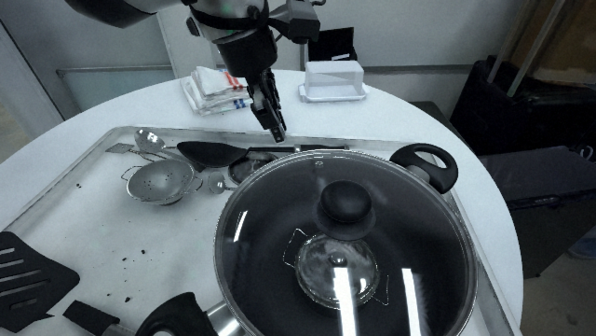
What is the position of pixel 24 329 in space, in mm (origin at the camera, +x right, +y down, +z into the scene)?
(-297, 175, 296)

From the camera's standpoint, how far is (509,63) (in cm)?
107.8

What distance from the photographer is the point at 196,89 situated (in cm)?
67.1

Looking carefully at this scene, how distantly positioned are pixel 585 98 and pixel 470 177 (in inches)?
32.35

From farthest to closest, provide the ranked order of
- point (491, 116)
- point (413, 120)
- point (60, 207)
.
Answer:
point (491, 116) → point (413, 120) → point (60, 207)

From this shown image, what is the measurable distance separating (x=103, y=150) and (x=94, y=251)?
0.237 meters

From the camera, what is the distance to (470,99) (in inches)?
47.83

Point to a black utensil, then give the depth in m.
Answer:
(212,151), 0.522 m

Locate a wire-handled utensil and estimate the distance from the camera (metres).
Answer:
[149, 147], 0.531 metres

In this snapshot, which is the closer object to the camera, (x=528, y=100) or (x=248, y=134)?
(x=248, y=134)

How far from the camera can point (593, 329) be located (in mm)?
938

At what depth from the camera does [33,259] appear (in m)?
0.329

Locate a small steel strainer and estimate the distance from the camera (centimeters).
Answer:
[159,189], 44.8 centimeters

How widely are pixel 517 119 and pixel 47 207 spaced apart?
4.300 ft

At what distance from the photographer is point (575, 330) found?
3.065ft

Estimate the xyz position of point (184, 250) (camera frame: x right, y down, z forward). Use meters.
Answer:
(-0.154, 0.112, 0.369)

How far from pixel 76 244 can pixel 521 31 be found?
1465mm

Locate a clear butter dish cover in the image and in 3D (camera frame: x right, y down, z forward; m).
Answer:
[317,79], at (0.046, -0.212, 0.655)

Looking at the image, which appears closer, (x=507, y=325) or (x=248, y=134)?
(x=507, y=325)

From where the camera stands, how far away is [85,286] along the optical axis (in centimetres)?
33.2

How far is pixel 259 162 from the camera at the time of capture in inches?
19.58
